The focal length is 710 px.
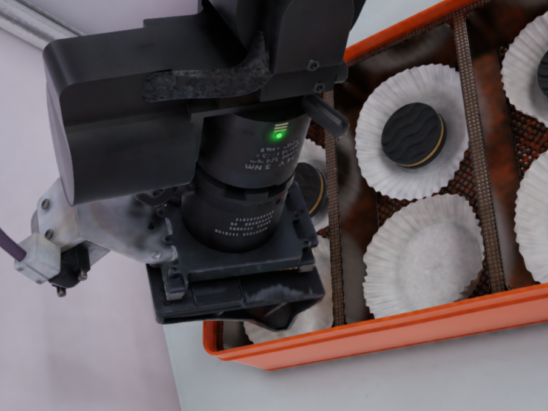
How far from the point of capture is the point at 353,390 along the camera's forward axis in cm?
47.4

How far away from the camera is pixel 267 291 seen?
0.410 m

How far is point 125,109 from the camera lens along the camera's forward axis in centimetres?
29.6

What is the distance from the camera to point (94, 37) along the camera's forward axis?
304mm

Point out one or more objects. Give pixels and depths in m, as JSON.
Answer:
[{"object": "round black cookie", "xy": [423, 134], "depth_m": 0.481}, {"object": "orange box", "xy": [367, 338], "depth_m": 0.440}]

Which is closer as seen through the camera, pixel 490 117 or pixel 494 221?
pixel 494 221

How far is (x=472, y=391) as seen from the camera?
42.0 centimetres

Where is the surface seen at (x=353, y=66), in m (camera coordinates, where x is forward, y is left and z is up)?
(0.504, -0.057, 0.099)

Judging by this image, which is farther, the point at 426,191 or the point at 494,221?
the point at 426,191

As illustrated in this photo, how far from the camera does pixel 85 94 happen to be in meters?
0.283

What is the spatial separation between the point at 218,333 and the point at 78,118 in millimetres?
253

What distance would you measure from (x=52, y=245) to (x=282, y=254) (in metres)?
0.124

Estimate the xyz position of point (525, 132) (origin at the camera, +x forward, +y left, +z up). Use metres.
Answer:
(0.449, -0.160, 0.046)

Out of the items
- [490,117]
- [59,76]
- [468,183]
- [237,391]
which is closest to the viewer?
[59,76]

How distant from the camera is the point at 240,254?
393 millimetres

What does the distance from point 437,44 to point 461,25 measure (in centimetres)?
3.1

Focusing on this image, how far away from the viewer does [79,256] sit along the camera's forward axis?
0.374m

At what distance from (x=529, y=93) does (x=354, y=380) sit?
221 millimetres
